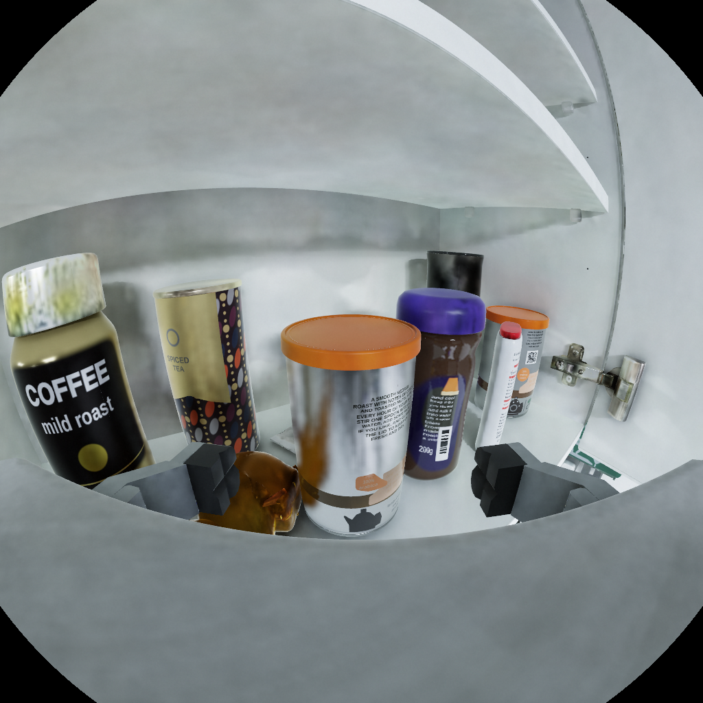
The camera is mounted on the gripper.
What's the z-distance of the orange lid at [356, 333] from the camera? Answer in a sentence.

Its depth is about 157 mm.

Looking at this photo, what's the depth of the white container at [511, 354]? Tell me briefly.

Estimated at 211 mm.

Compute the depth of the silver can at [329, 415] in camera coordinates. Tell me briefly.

Looks like 141 mm.

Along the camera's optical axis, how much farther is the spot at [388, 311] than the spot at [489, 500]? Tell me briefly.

Estimated 321 mm.

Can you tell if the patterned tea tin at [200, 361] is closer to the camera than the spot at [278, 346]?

yep

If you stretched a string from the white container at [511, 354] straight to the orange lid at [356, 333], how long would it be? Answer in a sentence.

I'd say 134 mm.

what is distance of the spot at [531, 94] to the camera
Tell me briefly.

About 82 mm from the camera.

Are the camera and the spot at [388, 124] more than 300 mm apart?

nope

